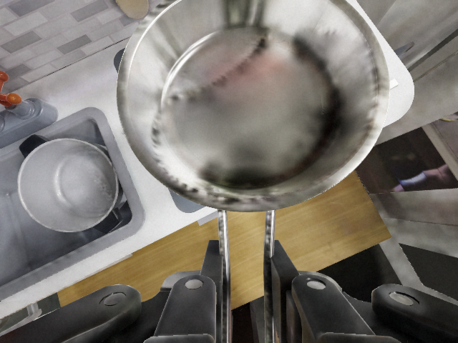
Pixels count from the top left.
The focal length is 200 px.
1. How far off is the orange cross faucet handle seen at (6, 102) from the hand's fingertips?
322 mm
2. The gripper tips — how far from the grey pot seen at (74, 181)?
334 mm
